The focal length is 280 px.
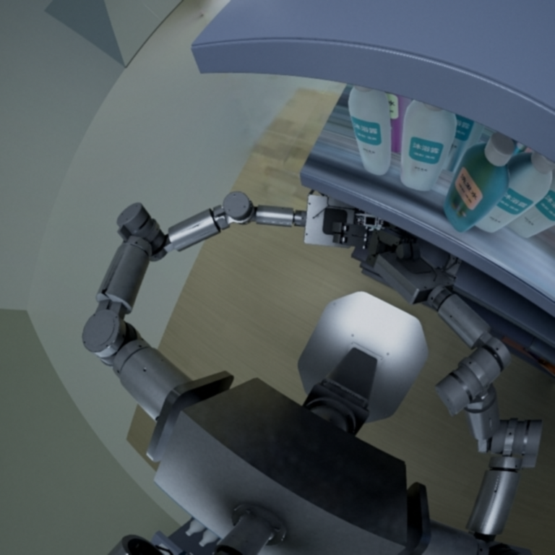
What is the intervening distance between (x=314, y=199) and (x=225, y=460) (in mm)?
588

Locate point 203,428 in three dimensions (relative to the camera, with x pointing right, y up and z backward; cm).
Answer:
(-8.9, -18.1, -29.4)

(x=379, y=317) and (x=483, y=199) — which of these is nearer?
(x=483, y=199)

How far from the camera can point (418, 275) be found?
1.532ft

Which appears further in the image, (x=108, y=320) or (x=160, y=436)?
(x=108, y=320)

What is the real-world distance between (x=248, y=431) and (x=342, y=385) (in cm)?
42.1

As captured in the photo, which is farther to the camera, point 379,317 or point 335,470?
point 379,317

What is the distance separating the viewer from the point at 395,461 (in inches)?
14.71

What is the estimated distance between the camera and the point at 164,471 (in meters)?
0.312

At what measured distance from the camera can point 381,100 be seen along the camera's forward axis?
248mm

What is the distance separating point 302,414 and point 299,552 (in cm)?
23.5

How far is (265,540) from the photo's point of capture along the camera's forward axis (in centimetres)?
21.7

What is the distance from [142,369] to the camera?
0.418m

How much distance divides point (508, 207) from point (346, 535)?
419 millimetres

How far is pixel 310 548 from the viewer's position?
22.3 cm

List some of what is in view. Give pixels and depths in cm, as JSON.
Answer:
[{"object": "white bottle", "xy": [375, 147], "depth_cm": 32.6}, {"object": "teal bottle", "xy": [474, 186], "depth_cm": 23.2}]

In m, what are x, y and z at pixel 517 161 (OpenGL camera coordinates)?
(0.236, 0.114, -0.185)

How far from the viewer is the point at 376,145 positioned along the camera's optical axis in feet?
1.056
